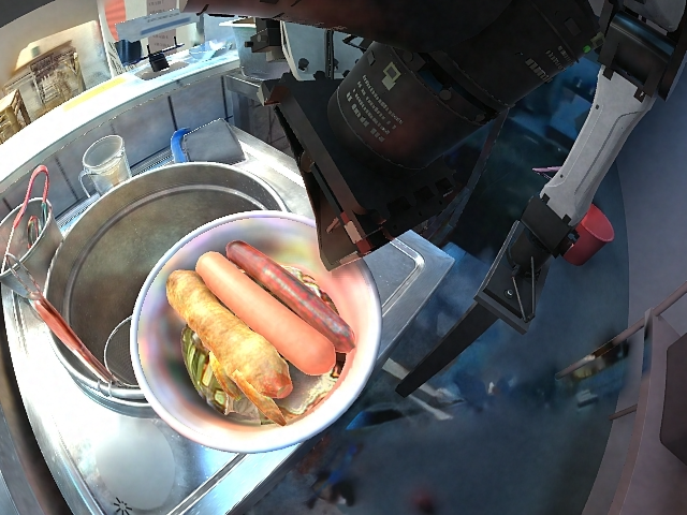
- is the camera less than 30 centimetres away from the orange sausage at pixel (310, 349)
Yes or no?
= yes
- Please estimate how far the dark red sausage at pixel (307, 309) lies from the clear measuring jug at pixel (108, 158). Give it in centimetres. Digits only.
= 55.3
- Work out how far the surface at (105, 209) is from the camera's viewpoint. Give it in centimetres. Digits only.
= 44.5
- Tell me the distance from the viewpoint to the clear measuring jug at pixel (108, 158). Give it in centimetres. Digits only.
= 45.0
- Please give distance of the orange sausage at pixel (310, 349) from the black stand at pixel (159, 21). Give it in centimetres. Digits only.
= 82.5
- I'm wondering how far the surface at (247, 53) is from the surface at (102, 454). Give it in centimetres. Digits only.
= 75.1
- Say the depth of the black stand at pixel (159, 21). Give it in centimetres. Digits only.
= 49.0
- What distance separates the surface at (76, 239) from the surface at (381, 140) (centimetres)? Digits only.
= 56.0
